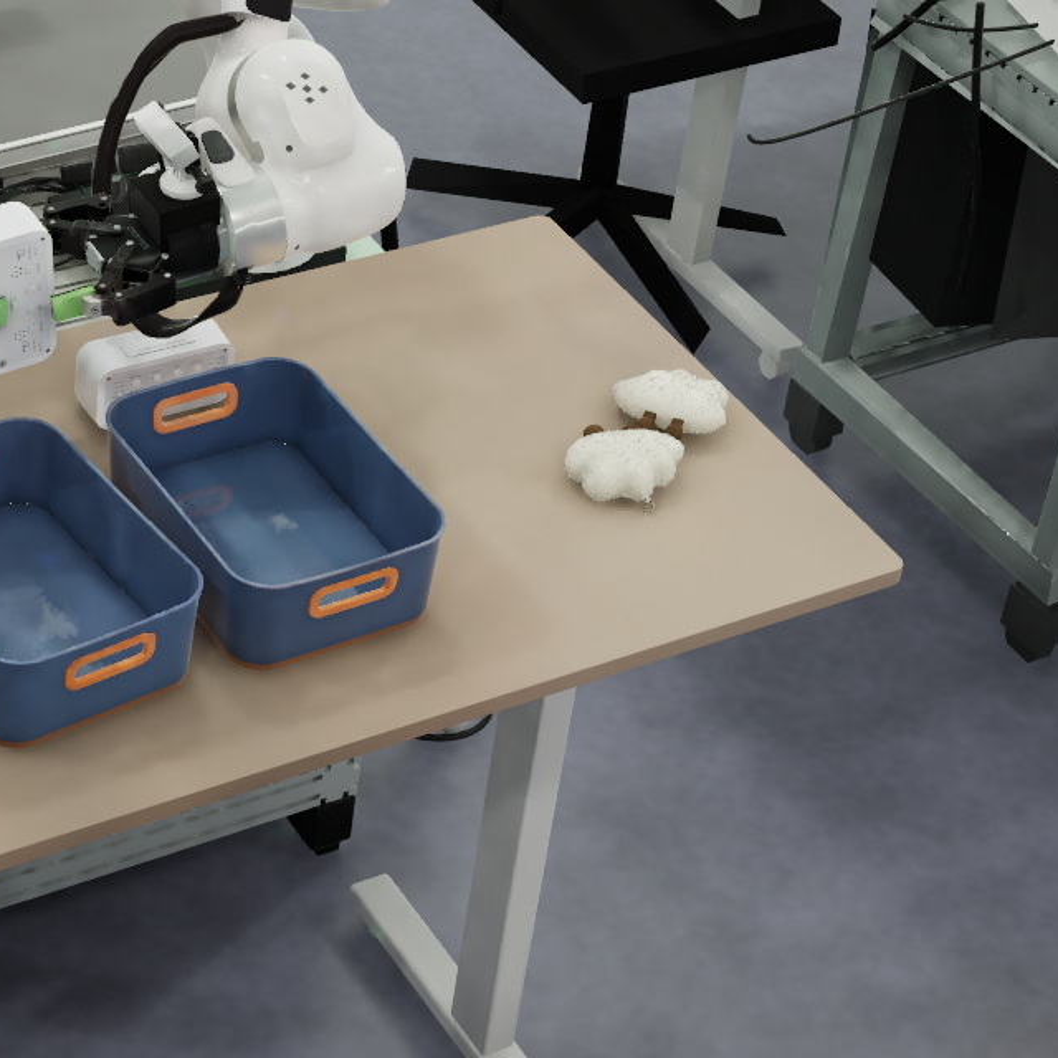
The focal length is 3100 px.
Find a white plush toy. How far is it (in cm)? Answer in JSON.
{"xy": [635, 450], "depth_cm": 272.9}
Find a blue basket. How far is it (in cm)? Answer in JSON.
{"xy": [341, 562], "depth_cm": 261.8}
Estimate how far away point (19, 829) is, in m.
2.36
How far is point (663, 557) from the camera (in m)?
2.68
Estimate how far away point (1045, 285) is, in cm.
385.4
